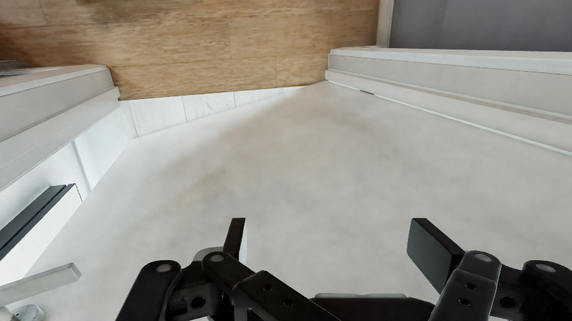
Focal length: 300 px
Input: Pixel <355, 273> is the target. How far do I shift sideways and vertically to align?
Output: Right: 60 mm, then down: 111 mm.
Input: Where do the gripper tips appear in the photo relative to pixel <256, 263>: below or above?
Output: Above.
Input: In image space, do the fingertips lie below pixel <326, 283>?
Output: No.
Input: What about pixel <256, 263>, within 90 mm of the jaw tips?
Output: No.
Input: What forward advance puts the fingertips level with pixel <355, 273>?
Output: ~115 mm.
